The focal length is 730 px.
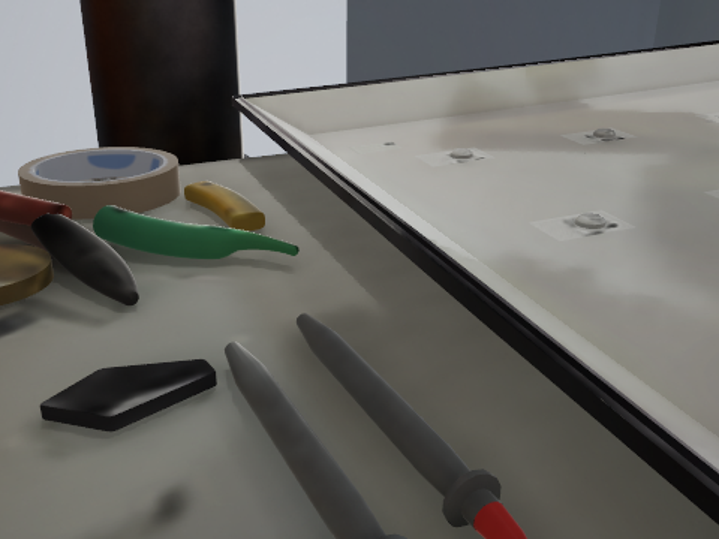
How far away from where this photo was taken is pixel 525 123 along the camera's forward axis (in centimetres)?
54.1

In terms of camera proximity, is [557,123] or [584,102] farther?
[584,102]

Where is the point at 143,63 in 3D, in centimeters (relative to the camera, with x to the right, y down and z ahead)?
(-21.1, -20.1, 70.9)

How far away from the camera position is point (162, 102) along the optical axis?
0.725 metres

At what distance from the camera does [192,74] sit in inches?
28.57

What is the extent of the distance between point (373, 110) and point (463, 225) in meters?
0.218

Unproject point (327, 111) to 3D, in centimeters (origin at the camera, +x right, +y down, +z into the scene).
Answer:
(-2.4, -11.7, 54.2)

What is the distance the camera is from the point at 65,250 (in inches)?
12.24

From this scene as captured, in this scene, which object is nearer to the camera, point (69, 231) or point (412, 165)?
point (69, 231)

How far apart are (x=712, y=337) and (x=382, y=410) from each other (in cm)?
13.1

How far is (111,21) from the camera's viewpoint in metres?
0.700

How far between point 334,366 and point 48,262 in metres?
0.150

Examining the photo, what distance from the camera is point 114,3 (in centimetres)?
69.1

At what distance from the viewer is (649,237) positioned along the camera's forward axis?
345 millimetres

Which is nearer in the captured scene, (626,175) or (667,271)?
(667,271)

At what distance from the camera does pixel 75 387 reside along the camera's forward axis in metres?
0.224

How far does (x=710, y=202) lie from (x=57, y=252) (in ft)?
1.062
